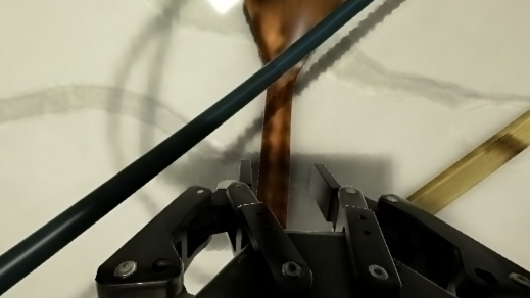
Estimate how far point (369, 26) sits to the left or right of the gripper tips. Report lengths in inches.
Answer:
My estimate is 2.5 inches right.
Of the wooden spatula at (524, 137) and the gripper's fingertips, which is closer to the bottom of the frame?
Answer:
The gripper's fingertips are closer to the bottom edge than the wooden spatula at (524, 137).
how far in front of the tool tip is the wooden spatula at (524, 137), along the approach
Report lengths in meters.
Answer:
I'd say 0.013 meters.
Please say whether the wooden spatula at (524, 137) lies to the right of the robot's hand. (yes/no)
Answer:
Yes.
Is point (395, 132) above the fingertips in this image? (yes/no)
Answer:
Yes.
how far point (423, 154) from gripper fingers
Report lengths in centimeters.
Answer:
Estimated at 11.9 centimeters.
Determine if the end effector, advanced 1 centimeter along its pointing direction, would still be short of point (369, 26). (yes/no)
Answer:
Yes.
